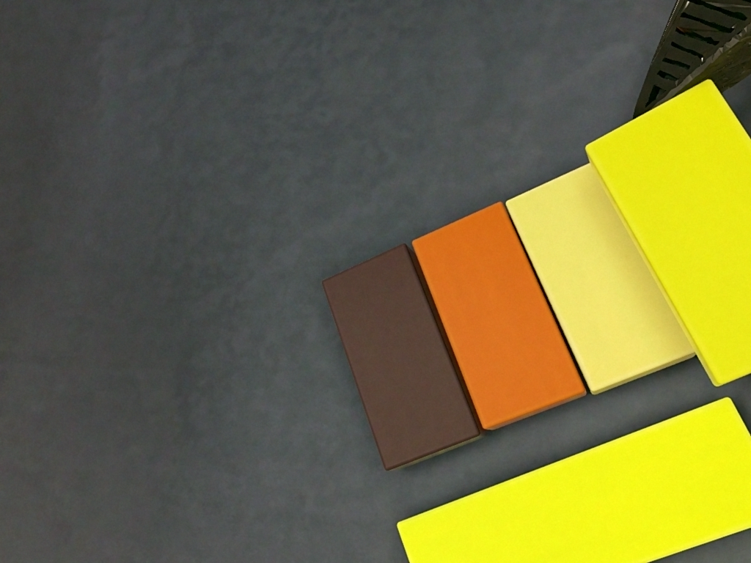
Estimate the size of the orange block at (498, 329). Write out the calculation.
Actual span ≈ 5.8 cm
Endpoints: (451, 222), (536, 413)
Span in pixels = √((536 − 451)² + (413 − 222)²) = 209 px
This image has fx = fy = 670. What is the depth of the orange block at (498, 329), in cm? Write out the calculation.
Depth = focal length × actual span ÷ span in pixels = 670 × 5.8 ÷ 209 = 18.6 cm
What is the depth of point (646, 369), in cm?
16.9
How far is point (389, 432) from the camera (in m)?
0.186
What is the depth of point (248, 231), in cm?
23.2
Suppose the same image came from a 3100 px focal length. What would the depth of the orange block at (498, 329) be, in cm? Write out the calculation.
Depth = focal length × actual span ÷ span in pixels = 3100 × 5.8 ÷ 209 = 86.0 cm
